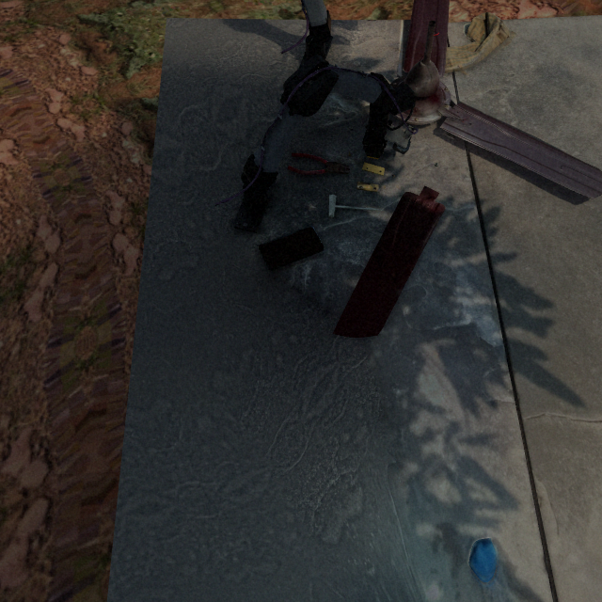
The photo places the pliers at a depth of 2.10 m.
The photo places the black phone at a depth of 1.97 m.
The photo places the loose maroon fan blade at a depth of 1.91 m.
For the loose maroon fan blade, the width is 0.12 m.
